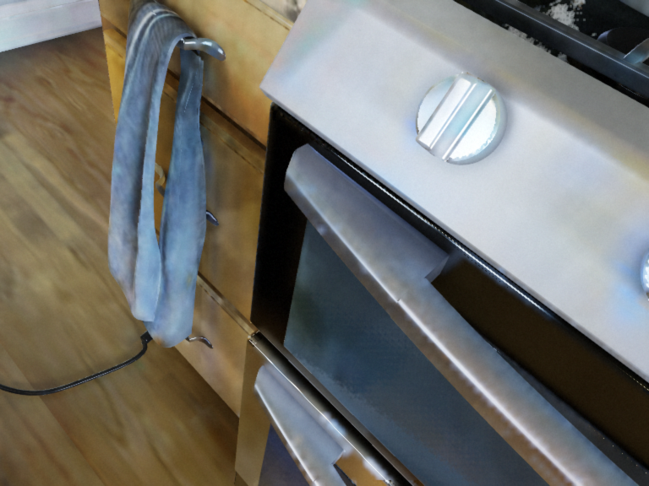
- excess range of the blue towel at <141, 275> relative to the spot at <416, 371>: 30 cm.
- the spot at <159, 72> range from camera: 50 cm.
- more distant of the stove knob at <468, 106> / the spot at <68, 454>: The spot at <68, 454>.
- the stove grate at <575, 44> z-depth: 30 cm.
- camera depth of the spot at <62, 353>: 111 cm.
